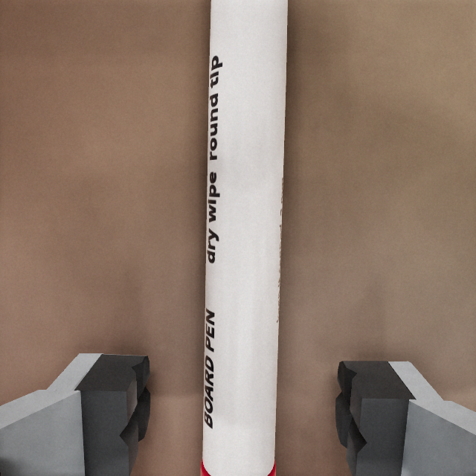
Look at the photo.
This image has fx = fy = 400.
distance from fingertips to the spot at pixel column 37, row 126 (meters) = 0.073
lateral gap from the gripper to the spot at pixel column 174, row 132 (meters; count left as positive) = +0.015
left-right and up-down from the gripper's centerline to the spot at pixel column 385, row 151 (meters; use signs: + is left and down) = -0.031, -0.052
